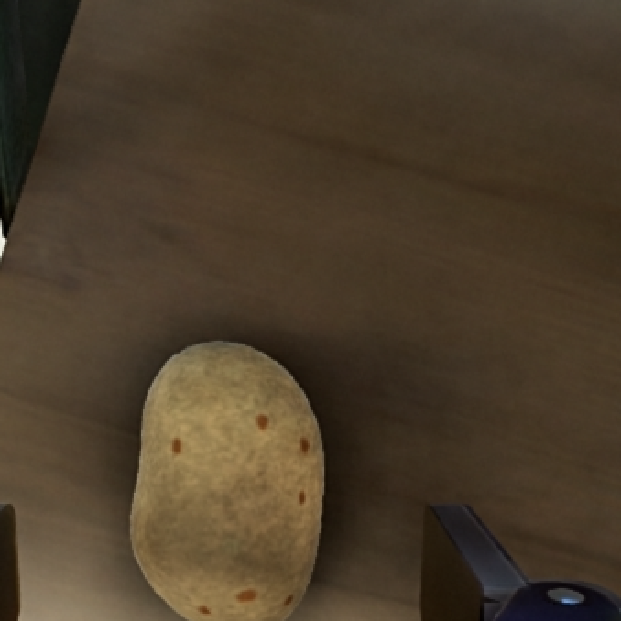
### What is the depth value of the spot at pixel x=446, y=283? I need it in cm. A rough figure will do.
19 cm

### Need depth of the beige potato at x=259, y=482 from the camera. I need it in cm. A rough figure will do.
14 cm

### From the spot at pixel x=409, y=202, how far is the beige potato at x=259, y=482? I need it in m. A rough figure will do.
0.08 m

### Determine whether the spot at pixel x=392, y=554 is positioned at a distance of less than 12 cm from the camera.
nope

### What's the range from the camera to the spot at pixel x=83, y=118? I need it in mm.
186 mm

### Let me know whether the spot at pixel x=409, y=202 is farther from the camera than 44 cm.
nope

